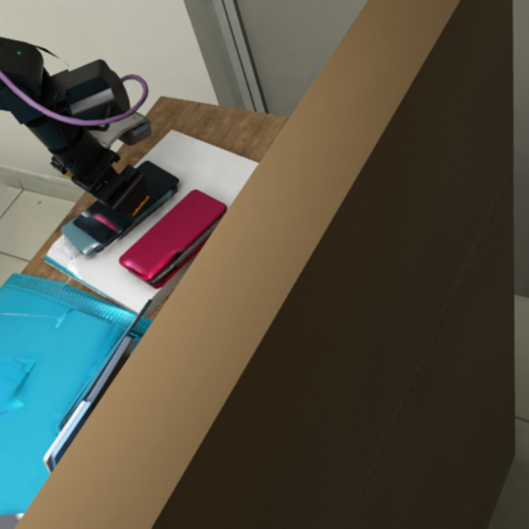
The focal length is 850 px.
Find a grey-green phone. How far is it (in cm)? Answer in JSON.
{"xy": [76, 238], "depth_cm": 120.3}
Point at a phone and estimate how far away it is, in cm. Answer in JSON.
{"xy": [121, 235], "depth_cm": 119.3}
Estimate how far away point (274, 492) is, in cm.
70.2
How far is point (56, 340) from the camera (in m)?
1.132
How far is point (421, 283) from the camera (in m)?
0.913
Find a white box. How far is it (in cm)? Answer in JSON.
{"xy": [47, 456], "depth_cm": 84.8}
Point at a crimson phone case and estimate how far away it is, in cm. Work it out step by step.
Position in the image: (195, 214)
Opposite edges: (133, 272), (212, 197)
Apparent size = sqrt((212 - 133)^2 + (272 - 197)^2) = 109 px
Physical size ≈ 15.4 cm
Distance from the camera = focal length * physical size / apparent size = 850 * 15.4 / 109 = 120.1 cm
